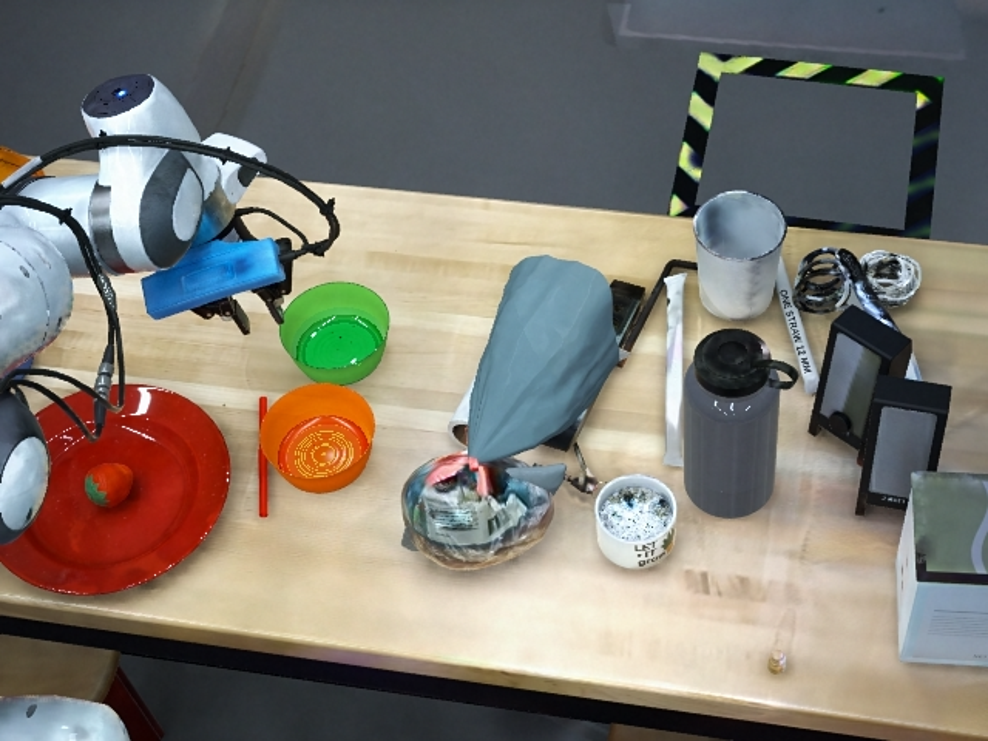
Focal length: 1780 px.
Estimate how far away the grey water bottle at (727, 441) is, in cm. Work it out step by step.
Real size ≈ 8.9 cm
Edge pixels: (684, 439), (776, 444)
Size in the image = √((776 - 684)² + (444 - 439)²) = 92 px
Distance = focal length × real size / size in the image = 1780 × 8.9 / 92 = 172.2 cm
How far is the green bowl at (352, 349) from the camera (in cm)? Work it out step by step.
Real size ≈ 11.8 cm
Edge pixels: (279, 334), (387, 334)
Size in the image = 387 - 279 = 108 px
Distance = focal length × real size / size in the image = 1780 × 11.8 / 108 = 194.5 cm
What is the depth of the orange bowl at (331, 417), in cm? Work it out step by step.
Real size ≈ 12.1 cm
Edge pixels: (281, 475), (361, 395)
Size in the image = √((361 - 281)² + (475 - 395)²) = 113 px
Distance = focal length × real size / size in the image = 1780 × 12.1 / 113 = 190.6 cm
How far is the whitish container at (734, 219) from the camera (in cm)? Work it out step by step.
Real size ≈ 14.0 cm
Edge pixels: (740, 191), (740, 320)
Size in the image = 320 - 191 = 129 px
Distance = focal length × real size / size in the image = 1780 × 14.0 / 129 = 193.2 cm
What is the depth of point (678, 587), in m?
1.75
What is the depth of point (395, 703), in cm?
276.5
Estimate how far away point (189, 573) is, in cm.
179.9
